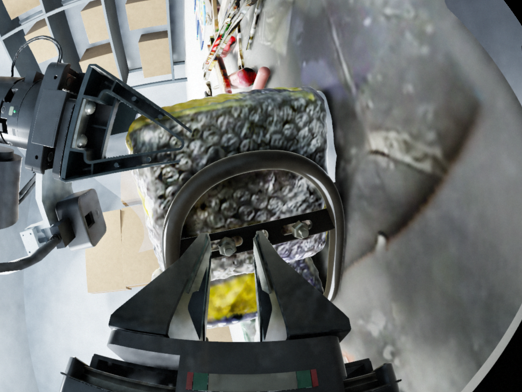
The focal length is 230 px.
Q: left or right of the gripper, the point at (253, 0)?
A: Pretty sure it's right.
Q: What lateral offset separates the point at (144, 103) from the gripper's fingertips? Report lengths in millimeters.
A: Should be 53 mm left.
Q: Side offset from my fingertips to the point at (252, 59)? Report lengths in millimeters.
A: For the point at (252, 59): 22 mm right.
